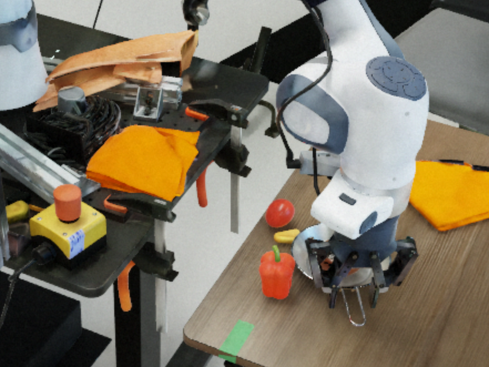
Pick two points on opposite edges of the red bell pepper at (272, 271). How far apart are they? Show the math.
Physical size ≈ 4.4 cm
Edge pixels: (259, 269), (292, 275)
Size in pixels = √((292 - 259)² + (275 - 269)²) = 34 px
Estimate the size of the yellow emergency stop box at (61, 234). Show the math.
Physical size ≈ 10.4 cm
Edge pixels: (36, 258), (91, 207)
Size in pixels = √((91 - 36)² + (258 - 207)²) = 75 px
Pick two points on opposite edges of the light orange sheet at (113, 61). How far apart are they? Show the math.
Physical size ≈ 6.8 cm
Edge pixels: (110, 45), (118, 84)
Size in pixels = √((118 - 110)² + (84 - 45)²) = 40 px
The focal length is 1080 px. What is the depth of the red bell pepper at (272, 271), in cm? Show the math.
Depth = focal length × physical size / size in pixels = 1080 × 4.4 / 34 = 139.8 cm
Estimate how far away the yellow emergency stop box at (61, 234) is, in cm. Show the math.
Depth = focal length × physical size / size in pixels = 1080 × 10.4 / 75 = 149.8 cm
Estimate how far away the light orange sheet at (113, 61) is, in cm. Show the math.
Depth = focal length × physical size / size in pixels = 1080 × 6.8 / 40 = 183.6 cm
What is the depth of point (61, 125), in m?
1.62
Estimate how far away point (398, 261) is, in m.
1.38
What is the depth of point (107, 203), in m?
1.55
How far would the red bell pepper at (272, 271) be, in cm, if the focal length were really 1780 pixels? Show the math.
Depth = focal length × physical size / size in pixels = 1780 × 4.4 / 34 = 230.4 cm
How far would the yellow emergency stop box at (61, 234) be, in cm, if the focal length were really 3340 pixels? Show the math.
Depth = focal length × physical size / size in pixels = 3340 × 10.4 / 75 = 463.1 cm
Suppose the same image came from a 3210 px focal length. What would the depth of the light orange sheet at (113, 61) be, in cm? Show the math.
Depth = focal length × physical size / size in pixels = 3210 × 6.8 / 40 = 545.7 cm
